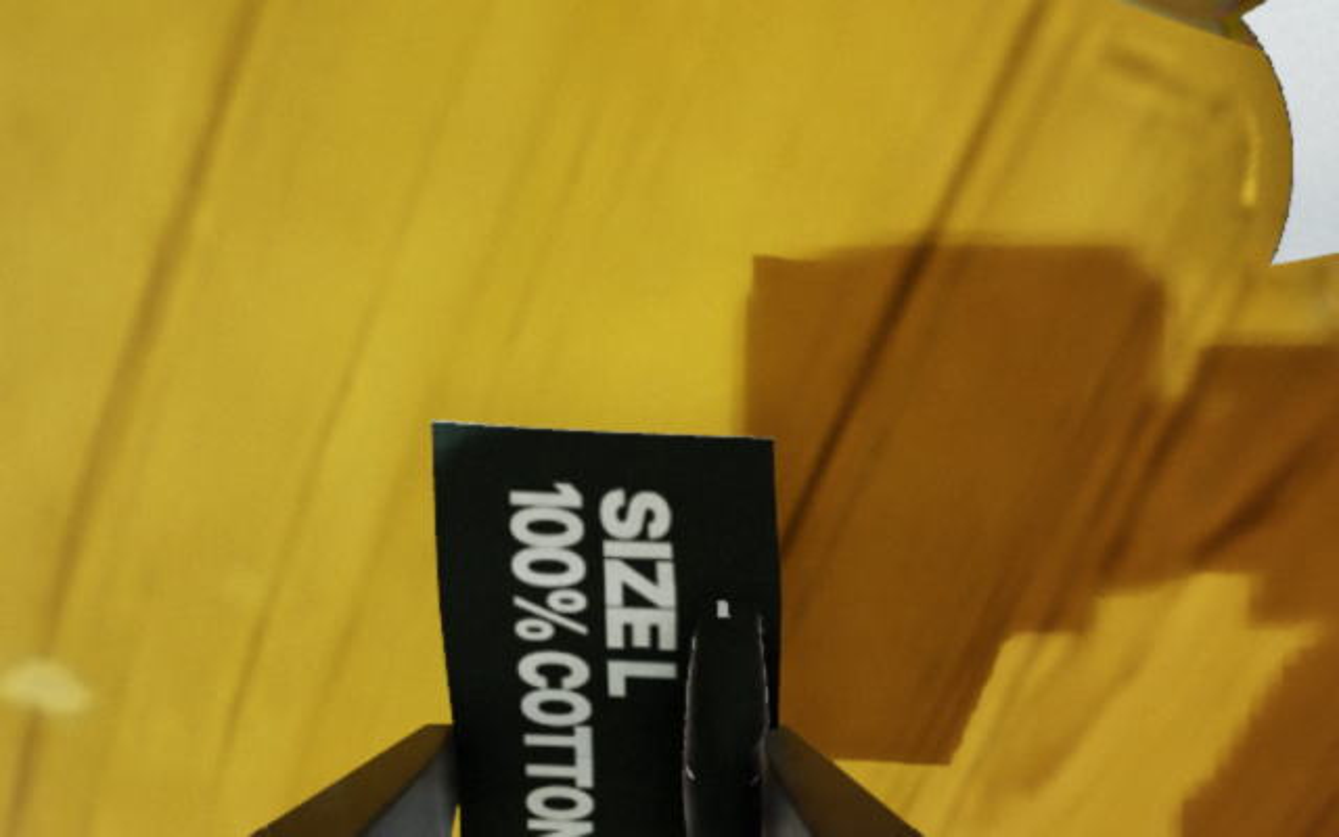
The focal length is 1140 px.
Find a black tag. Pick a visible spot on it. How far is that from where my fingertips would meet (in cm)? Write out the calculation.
Where the fingertips would meet: at (621, 745), depth ~ 15.2 cm
Black tag: at (670, 589), depth ~ 14.1 cm
Forward = object depth - fingertip depth = 14.1 - 15.2 = -1.1 cm
Right of the fingertips ~ 0.7 cm
Down from the fingertips ~ -2.3 cm
Total distance = sqrt(forward**2 + right**2 + down**2) = sqrt((-1.1)**2 + 0.7**2 + (-2.3)**2) = 2.6 cm
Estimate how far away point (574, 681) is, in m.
0.145
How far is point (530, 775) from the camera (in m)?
0.151
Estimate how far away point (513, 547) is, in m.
0.140
